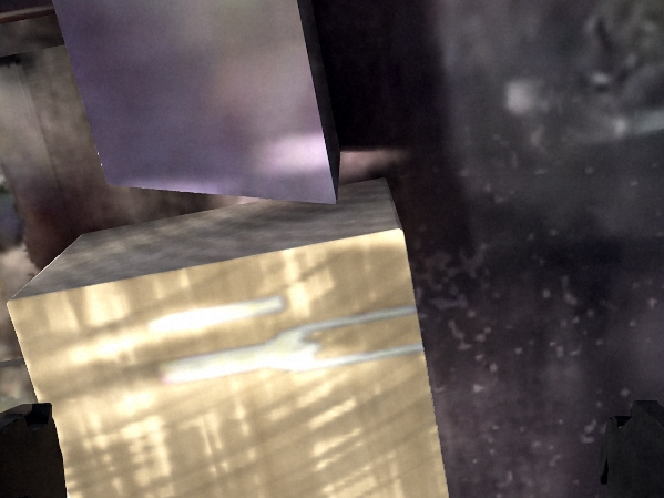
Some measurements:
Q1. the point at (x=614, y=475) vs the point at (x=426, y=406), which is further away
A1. the point at (x=426, y=406)

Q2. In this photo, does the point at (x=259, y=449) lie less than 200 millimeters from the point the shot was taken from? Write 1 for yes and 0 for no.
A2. 1

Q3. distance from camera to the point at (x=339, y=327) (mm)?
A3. 141 millimeters

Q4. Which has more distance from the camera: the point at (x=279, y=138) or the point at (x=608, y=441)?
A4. the point at (x=279, y=138)

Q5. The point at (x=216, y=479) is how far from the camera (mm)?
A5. 149 millimeters

